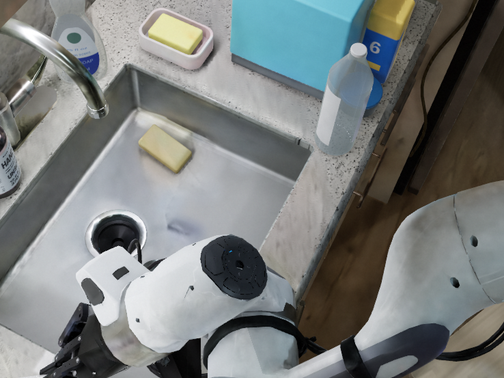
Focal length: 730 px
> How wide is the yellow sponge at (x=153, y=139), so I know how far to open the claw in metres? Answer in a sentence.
Measured across, the yellow sponge at (x=153, y=139) comes to 0.05 m.
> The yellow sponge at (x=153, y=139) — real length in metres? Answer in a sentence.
The overall length of the yellow sponge at (x=153, y=139) works out to 0.11 m.
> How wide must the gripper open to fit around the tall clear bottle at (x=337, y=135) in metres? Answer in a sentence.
The tall clear bottle at (x=337, y=135) has a width of 0.07 m.
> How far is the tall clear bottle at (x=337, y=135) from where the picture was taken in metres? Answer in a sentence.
The depth at the tall clear bottle at (x=337, y=135) is 1.26 m.
